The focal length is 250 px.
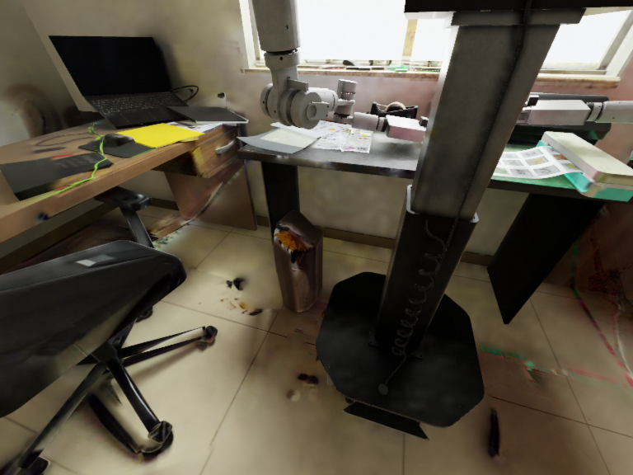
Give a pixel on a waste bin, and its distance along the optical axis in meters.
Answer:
[297,230], 1.091 meters

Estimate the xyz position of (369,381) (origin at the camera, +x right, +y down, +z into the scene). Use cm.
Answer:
(16.0, 43.4, 76.4)

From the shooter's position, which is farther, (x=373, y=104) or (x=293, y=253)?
(x=373, y=104)

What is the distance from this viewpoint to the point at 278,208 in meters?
1.307

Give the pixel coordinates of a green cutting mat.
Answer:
[559, 184]

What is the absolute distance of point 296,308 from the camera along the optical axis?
125.4 centimetres

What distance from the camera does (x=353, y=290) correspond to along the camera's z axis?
3.408ft

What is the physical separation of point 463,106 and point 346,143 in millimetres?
598

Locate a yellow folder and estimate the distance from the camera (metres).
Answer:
(160, 137), 1.051 metres

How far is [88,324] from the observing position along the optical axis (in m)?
0.626

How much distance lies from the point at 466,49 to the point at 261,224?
5.289 ft

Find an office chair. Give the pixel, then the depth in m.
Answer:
[95, 299], 0.678 m

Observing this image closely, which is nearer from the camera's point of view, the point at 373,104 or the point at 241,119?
the point at 373,104

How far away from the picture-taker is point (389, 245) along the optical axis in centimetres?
162.4

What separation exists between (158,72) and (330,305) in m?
1.512

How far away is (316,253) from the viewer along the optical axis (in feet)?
3.714

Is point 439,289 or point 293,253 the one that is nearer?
point 439,289

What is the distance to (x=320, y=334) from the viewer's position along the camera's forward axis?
0.886m

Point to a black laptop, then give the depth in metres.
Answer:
(109, 61), 1.262 metres

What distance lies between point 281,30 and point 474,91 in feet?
1.283

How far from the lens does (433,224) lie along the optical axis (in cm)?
53.8

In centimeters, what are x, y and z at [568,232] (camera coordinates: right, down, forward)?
(89.9, -1.9, 90.3)
